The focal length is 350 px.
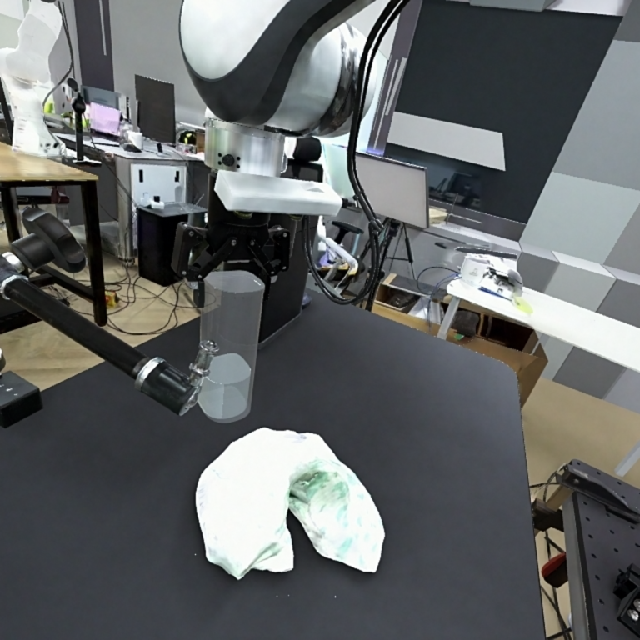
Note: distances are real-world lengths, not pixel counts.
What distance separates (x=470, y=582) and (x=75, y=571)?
41.1 centimetres

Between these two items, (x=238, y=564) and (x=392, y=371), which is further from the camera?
(x=392, y=371)

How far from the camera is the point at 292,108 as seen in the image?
0.271 metres

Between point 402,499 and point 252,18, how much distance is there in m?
0.523

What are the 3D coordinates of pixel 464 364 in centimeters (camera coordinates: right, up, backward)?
(34.4, -10.6, -83.3)

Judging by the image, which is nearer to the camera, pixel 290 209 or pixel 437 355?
pixel 290 209

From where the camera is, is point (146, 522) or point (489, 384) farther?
point (489, 384)

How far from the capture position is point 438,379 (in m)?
0.753

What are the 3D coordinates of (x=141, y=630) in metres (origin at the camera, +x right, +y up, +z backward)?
(-0.156, -0.271, -0.305)

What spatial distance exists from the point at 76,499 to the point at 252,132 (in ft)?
1.447

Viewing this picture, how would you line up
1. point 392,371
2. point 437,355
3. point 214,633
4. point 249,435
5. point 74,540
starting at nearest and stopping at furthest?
1. point 214,633
2. point 74,540
3. point 249,435
4. point 392,371
5. point 437,355

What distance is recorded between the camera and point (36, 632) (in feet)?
0.954

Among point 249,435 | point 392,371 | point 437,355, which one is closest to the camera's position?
point 249,435

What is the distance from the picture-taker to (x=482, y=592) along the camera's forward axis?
0.389 m

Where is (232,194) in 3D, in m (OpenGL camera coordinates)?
(-0.078, 0.112, -0.312)

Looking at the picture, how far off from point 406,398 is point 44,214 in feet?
1.967

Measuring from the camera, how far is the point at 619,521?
1.653ft

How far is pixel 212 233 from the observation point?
1.350 ft

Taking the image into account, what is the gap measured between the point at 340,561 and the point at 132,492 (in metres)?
0.250

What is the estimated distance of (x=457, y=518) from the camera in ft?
1.524

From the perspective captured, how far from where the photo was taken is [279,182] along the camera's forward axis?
1.171 feet

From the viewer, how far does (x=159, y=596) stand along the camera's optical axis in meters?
0.329

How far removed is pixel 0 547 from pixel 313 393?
1.395 ft
